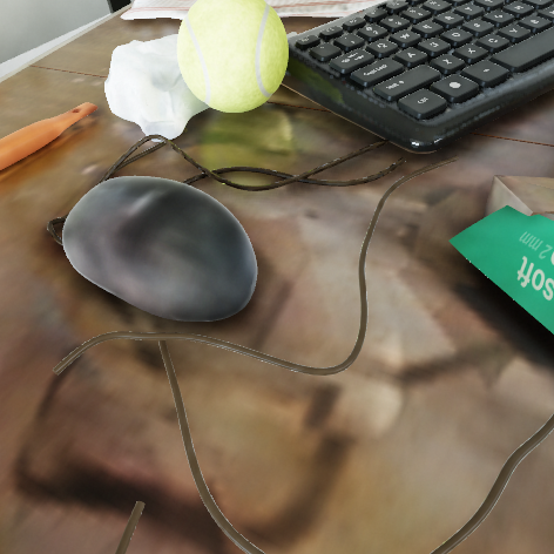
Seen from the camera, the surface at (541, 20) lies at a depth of 31 cm.
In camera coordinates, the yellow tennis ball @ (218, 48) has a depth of 25 cm.
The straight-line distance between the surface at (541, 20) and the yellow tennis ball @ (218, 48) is 21 cm.
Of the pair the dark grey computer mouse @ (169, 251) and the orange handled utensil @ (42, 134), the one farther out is the orange handled utensil.
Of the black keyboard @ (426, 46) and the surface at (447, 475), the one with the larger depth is the black keyboard @ (426, 46).
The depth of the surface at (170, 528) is 13 cm.
